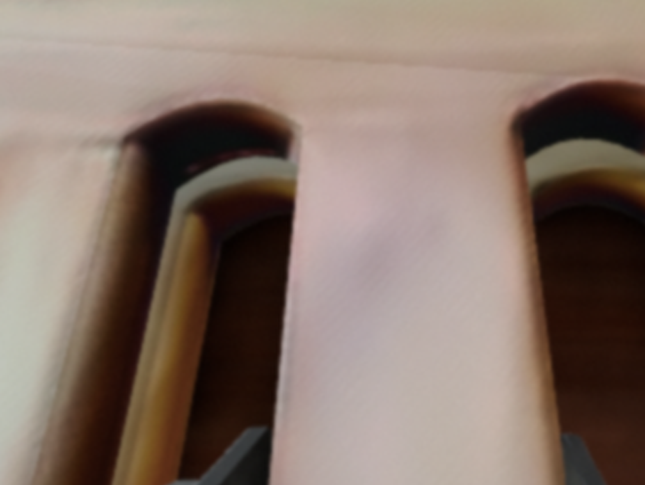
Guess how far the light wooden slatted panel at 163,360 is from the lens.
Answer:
21 cm
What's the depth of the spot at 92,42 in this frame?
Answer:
25 cm
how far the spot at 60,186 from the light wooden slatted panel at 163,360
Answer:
7 cm
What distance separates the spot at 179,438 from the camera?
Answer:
22 cm
